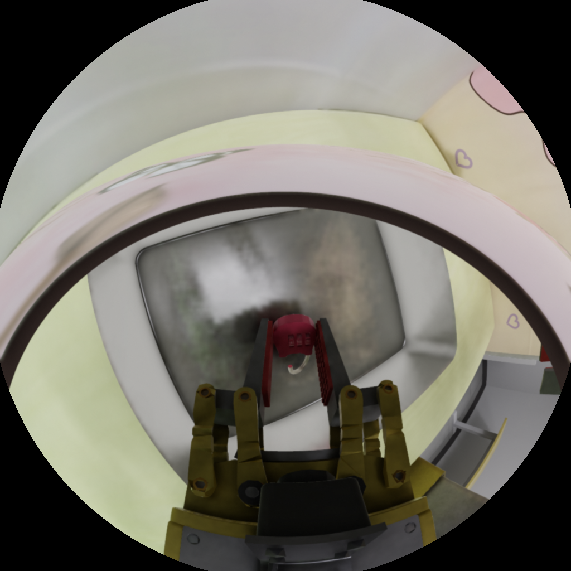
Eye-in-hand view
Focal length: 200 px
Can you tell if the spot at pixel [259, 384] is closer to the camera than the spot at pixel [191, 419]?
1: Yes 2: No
1
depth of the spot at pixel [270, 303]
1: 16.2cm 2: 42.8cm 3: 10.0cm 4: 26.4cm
1
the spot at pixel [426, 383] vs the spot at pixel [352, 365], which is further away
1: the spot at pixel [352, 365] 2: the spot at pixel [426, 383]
1
